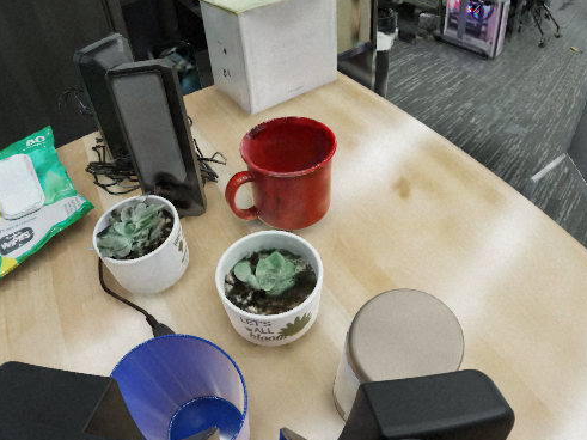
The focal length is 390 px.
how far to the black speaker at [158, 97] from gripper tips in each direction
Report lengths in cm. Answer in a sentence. Go 8.3 cm to the left, 12.3 cm up and 22.7 cm forward.
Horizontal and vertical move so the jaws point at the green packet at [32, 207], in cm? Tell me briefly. Shift it 26.4 cm to the left and 0.1 cm up.
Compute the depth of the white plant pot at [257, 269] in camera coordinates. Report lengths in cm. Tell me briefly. Roughly 29.5 cm.
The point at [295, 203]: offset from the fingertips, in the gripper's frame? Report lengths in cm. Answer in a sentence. Go 3.7 cm to the right, 2.7 cm up and 23.4 cm forward.
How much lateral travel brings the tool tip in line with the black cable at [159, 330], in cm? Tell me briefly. About 7.9 cm to the left, I think.
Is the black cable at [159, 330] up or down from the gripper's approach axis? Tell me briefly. The gripper should go down.
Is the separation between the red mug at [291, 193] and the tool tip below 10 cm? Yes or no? no
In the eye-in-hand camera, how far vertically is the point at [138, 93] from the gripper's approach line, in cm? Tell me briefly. Just 12.7 cm up.
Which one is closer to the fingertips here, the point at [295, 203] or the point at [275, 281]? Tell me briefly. The point at [275, 281], it's closer.
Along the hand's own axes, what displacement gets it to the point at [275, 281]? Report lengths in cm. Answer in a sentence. It's 1.6 cm to the right, 1.1 cm down and 15.7 cm forward.
